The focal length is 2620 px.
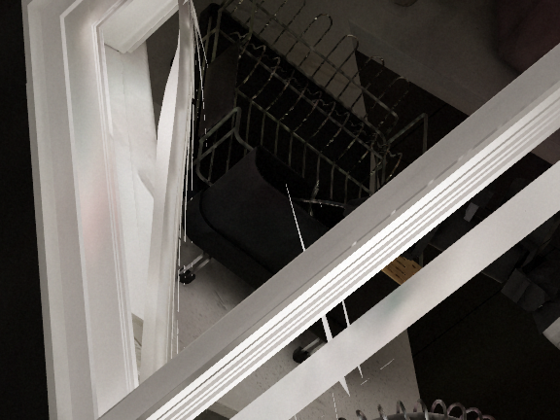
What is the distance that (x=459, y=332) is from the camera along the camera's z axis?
457.5cm

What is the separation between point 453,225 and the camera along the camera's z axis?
308.4 cm

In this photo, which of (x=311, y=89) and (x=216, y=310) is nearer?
(x=216, y=310)

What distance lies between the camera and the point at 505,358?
4.643 metres

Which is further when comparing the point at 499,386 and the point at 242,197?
the point at 499,386

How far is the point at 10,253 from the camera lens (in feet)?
9.158

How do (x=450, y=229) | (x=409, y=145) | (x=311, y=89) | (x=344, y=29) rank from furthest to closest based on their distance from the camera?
1. (x=409, y=145)
2. (x=344, y=29)
3. (x=311, y=89)
4. (x=450, y=229)

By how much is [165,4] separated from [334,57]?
32.44 inches

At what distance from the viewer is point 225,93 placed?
326.7 cm

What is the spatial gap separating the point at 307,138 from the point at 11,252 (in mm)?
831

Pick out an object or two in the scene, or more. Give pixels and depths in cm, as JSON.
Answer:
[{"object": "black dish rack", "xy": [303, 132], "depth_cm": 354.5}]

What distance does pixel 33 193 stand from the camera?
9.203 feet

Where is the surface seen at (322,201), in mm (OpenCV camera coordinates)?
(51, -10, 3130)

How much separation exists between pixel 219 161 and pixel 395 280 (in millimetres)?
303

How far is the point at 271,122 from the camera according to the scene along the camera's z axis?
3498mm

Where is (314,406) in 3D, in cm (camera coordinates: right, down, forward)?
(4.3, 24.5, 326.0)

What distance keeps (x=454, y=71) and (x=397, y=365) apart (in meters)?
0.771

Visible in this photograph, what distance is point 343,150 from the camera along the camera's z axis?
359.6 centimetres
